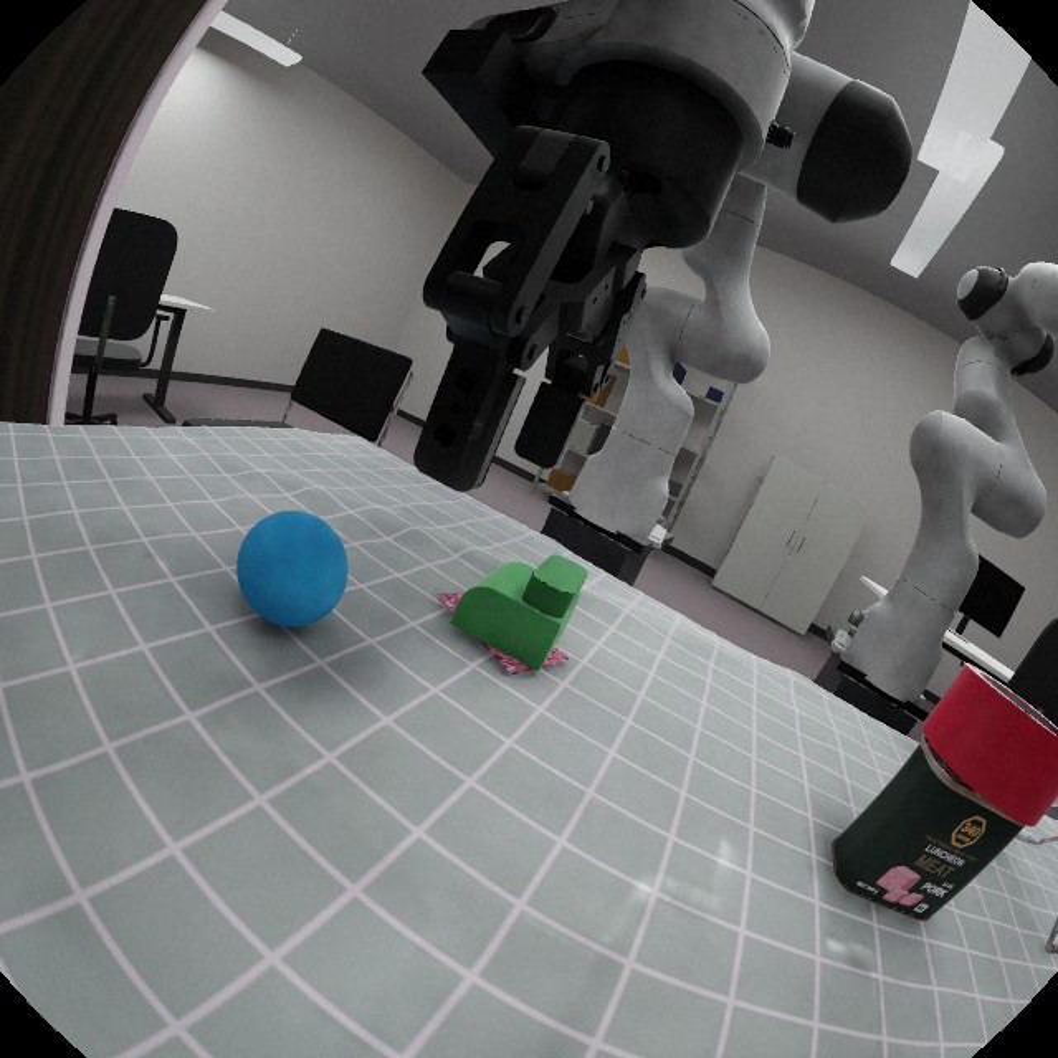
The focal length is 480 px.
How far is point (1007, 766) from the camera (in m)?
0.118
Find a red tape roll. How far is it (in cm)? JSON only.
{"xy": [976, 706], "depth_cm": 14.7}
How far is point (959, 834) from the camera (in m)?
0.137
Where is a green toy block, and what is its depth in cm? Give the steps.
Position in the image: (503, 610)
Opposite edges: (484, 578), (567, 623)
Span in pixels = sqrt((567 - 484)^2 + (623 - 578)^2) = 94 px
Real span: about 5.9 cm
Depth = focal length * real span / span in pixels = 480 * 5.9 / 94 = 30.1 cm
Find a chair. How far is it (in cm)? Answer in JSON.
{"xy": [338, 389], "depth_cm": 139.7}
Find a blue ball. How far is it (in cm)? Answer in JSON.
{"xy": [305, 566], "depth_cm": 20.4}
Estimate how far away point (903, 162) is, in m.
0.144
